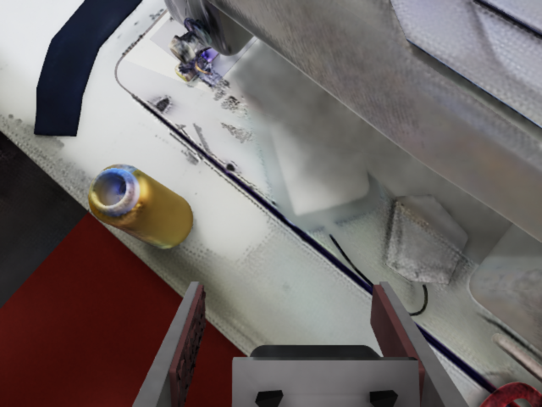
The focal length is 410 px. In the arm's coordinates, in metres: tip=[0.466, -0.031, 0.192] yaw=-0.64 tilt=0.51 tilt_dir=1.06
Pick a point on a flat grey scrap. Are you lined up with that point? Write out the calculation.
Flat grey scrap: at (416, 231)
Spot straight below the gripper: (295, 296)
Gap right in the image ≈ 0.099 m
Gap up in the image ≈ 0.051 m
Image right, in the arm's axes = (cos(yaw), sin(yaw)) = (cos(-0.64), sin(-0.64)) = (0.802, -0.597)
Image up, in the arm's axes = (-sin(yaw), cos(yaw)) = (0.597, 0.802)
Move = gap right × image right + gap up × image up = 0.099 × (0.802, -0.597) + 0.051 × (0.597, 0.802) = (0.110, -0.018) m
Target = tip + move = (0.466, -0.031) + (0.110, -0.018) = (0.576, -0.049) m
Distance to move = √(0.110² + (-0.018)²) = 0.111 m
Lined up (within 0.02 m)? 0.111 ≥ 0.02, so no
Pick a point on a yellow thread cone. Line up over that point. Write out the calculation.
Yellow thread cone: at (118, 208)
Spot straight below the gripper: (295, 296)
Gap right in the image ≈ -0.104 m
Gap up in the image ≈ 0.054 m
Image right, in the arm's axes = (cos(yaw), sin(yaw)) = (cos(-0.64), sin(-0.64)) = (0.802, -0.597)
Image up, in the arm's axes = (-sin(yaw), cos(yaw)) = (0.597, 0.802)
Move = gap right × image right + gap up × image up = -0.104 × (0.802, -0.597) + 0.054 × (0.597, 0.802) = (-0.051, 0.105) m
Target = tip + move = (0.466, -0.031) + (-0.051, 0.105) = (0.415, 0.074) m
Distance to move = √((-0.051)² + 0.105²) = 0.117 m
Already lined up (within 0.02 m)? 0.117 ≥ 0.02, so no
